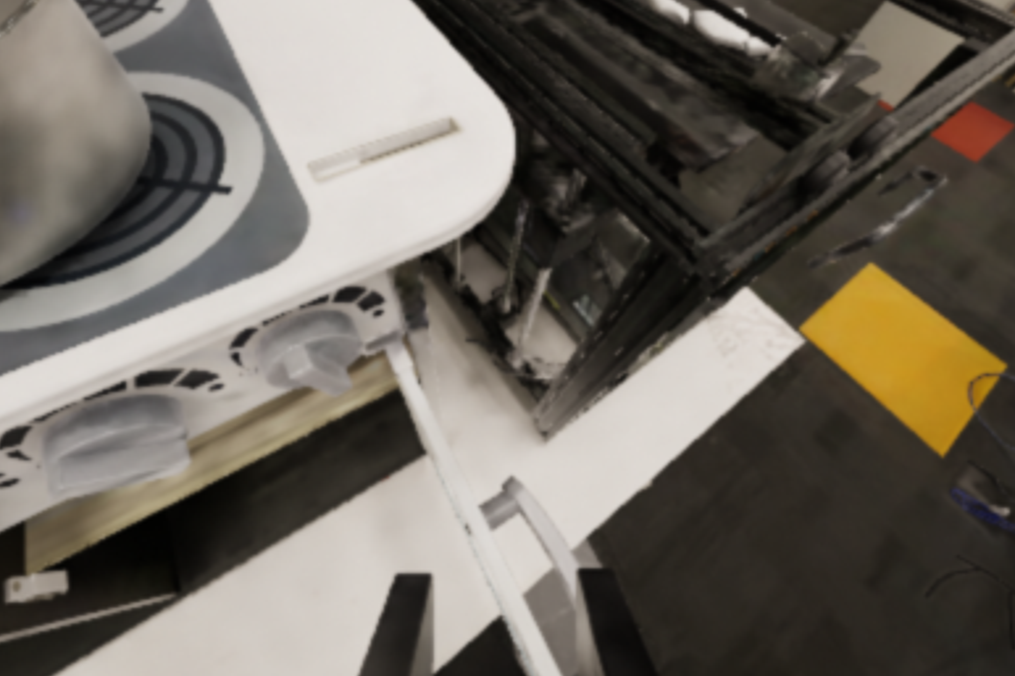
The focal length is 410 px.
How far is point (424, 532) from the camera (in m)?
0.54
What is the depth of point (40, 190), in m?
0.11
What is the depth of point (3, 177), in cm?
10.0
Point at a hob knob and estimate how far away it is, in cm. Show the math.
Position in the image: (135, 443)
Edges: (105, 402), (123, 486)
Apparent size = sqrt((123 - 105)^2 + (486 - 402)^2) = 86 px
Real size: about 3.1 cm
Depth = focal length * real size / apparent size = 410 * 3.1 / 86 = 14.8 cm
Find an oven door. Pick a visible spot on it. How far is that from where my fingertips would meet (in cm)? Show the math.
Where the fingertips would meet: pixel (503, 627), depth: about 7.8 cm
Oven door: pixel (448, 474), depth: about 19.4 cm
Ahead = object depth - fingertip depth = 19.4 - 7.8 = 11.6 cm
Right of the fingertips: about -2.2 cm
Down from the fingertips: about 2.5 cm
Straight-line distance = sqrt(ahead^2 + right^2 + down^2) = sqrt(11.6^2 + (-2.2)^2 + 2.5^2) = 12.1 cm
